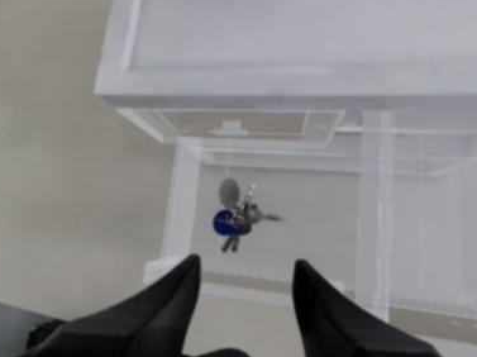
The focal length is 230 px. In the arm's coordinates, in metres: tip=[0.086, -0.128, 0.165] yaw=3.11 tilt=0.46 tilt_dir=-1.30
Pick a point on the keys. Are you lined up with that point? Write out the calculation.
Keys: at (238, 218)
Going straight down, the gripper lands at: (266, 249)
Gap right in the picture: about -0.032 m
Gap up in the picture: about 0.035 m
Picture right, in the arm's axes = (cos(yaw), sin(yaw)) = (cos(3.11), sin(3.11)) = (-1.000, 0.032)
Picture up, in the arm's axes = (-sin(yaw), cos(yaw)) = (-0.032, -1.000)
Move = gap right * picture right + gap up * picture up = -0.032 * (-1.000, 0.032) + 0.035 * (-0.032, -1.000) = (0.031, -0.036) m
New position = tip + move = (0.086, -0.128) + (0.031, -0.036) = (0.117, -0.164) m
Length of the move = sqrt(0.031^2 + (-0.036)^2) = 0.048 m
Lined up (within 0.02 m)? 0.048 >= 0.02, so no
